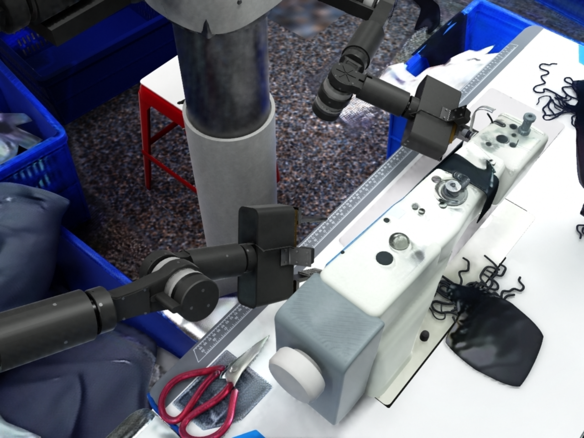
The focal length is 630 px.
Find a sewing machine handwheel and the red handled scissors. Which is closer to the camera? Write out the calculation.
Sewing machine handwheel: at (295, 383), depth ~ 74.6 cm
Red handled scissors: at (236, 367), depth ~ 95.7 cm
Compare the depths: 74.6 < 95.7
Closer: sewing machine handwheel
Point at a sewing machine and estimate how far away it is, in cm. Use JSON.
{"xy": [394, 278], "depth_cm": 79.9}
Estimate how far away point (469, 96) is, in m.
1.330
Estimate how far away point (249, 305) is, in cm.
91.8
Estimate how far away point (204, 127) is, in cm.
115.9
